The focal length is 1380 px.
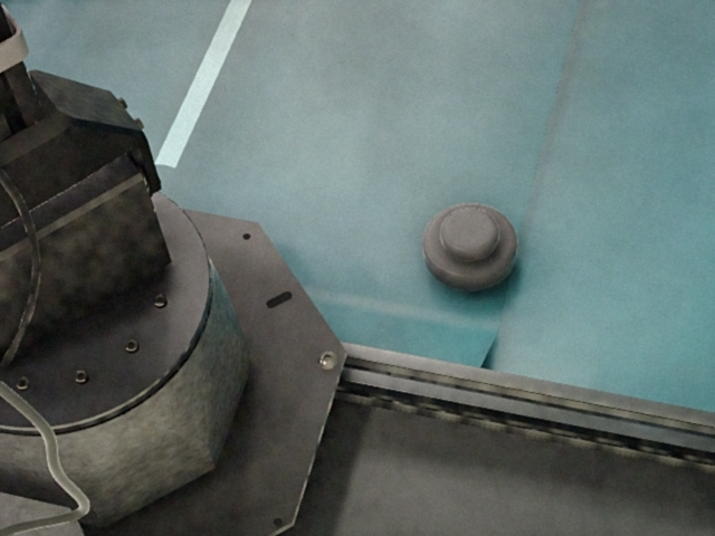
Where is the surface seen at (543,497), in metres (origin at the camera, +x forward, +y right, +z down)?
(0.600, 0.081, 0.099)

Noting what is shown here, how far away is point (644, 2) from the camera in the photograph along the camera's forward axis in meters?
0.765

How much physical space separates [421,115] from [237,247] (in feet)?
0.454

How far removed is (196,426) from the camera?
0.557 meters

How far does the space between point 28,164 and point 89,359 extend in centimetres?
9.7

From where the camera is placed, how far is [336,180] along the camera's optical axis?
708 mm

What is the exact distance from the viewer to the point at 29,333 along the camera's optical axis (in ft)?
1.743

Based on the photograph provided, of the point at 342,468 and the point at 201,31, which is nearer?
the point at 342,468

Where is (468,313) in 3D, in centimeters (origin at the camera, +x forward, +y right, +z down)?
(65.6, 5.3, 2.1)

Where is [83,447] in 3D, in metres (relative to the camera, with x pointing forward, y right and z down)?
(0.528, -0.105, 0.068)

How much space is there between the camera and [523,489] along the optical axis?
60.2cm

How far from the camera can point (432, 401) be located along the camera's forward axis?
61.1cm

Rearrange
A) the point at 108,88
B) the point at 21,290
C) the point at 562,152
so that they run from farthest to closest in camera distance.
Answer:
the point at 108,88 > the point at 562,152 > the point at 21,290

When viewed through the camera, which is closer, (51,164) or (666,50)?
(51,164)

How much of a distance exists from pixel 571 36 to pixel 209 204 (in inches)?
8.64

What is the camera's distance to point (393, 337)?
0.642 metres

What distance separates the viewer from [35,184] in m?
0.475

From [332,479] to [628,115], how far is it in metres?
0.254

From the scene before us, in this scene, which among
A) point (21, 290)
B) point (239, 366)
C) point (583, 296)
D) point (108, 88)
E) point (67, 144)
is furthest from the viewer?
point (108, 88)

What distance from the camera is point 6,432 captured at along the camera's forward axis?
52.6 centimetres

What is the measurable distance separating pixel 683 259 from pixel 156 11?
0.330 meters

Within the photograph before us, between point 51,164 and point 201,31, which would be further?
point 201,31

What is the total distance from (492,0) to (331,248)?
18.9 centimetres
